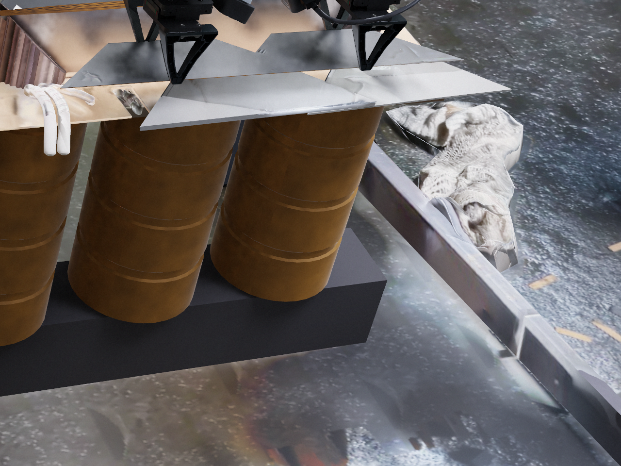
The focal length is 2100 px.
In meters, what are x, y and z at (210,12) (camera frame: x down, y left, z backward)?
(-0.254, 0.115, -2.423)

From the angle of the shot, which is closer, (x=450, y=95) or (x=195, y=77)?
(x=195, y=77)

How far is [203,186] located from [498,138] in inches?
37.17

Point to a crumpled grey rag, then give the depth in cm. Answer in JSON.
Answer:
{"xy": [481, 157], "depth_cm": 348.6}

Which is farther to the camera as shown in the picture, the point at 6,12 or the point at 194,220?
the point at 194,220

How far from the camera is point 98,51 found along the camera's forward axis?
100.96 inches

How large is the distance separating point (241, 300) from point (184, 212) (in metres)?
0.247

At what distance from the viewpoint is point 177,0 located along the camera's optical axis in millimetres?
2408

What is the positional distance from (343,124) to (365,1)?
0.271 meters

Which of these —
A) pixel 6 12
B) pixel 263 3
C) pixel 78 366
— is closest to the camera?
pixel 6 12

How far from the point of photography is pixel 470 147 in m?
3.512

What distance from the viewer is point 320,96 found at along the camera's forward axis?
2576 millimetres

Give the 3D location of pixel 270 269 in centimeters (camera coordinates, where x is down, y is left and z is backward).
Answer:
(5.0, 5.5, -289.3)

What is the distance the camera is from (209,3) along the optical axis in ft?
7.931

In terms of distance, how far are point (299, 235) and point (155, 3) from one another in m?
0.549

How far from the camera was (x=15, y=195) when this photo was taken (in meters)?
2.563

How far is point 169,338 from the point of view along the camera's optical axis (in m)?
2.906

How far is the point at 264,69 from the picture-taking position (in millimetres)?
2519
